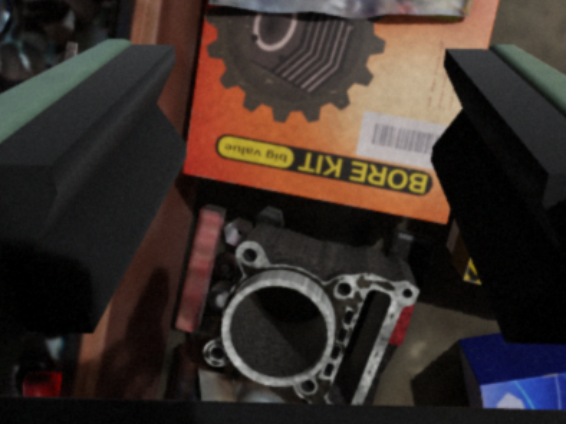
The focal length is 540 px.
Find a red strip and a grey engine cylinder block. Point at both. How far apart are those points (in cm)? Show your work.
Red strip: pixel (200, 285), depth ≈ 41.4 cm
Grey engine cylinder block: pixel (296, 354), depth ≈ 37.3 cm
Gap in the image plane ≈ 8.6 cm
Depth gap = 41.4 - 37.3 = 4.1 cm
Distance = sqrt(gap in the image plane^2 + depth gap^2) = sqrt(8.6^2 + 4.1^2) = 9.5 cm
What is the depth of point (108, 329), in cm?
30.0
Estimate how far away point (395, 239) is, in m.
0.399
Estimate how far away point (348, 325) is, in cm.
35.0
